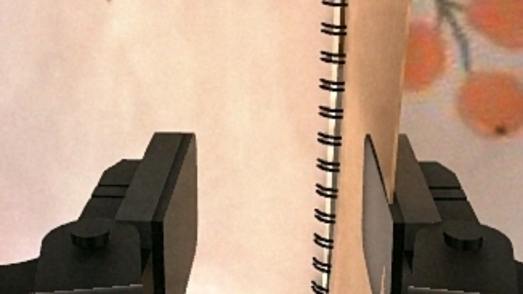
How far should the fingers shift up or down, in the wrist frame, to be in line with the spot at pixel (214, 262)?
A) 8.1 cm up B) 8.1 cm down
Answer: B) 8.1 cm down
The spot at pixel (66, 182): left or right of the hand?
A) right B) left
Answer: B) left
Along the approach direction, how far is the spot at pixel (66, 182) past the fingertips?
A) 14.3 cm B) 7.0 cm C) 3.4 cm D) 1.7 cm
Answer: A) 14.3 cm
For alignment with the spot at pixel (214, 262), what lateral step should the arm take?
A) 2.3 cm left B) 2.3 cm right
Answer: A) 2.3 cm left
Forward gap along the gripper's pointing direction between gripper tips and the spot at pixel (74, 167)?
A) 6.7 cm B) 29.8 cm C) 3.2 cm D) 14.2 cm
Answer: D) 14.2 cm
what's the side-to-side gap from the fingers to the spot at pixel (74, 167)
A) 7.0 cm left B) 7.0 cm right
Answer: A) 7.0 cm left
How far ahead of the fingertips is the spot at pixel (214, 262), measured along the gripper's pointing direction?
A) 13.0 cm B) 6.4 cm C) 9.1 cm D) 18.4 cm
Answer: A) 13.0 cm
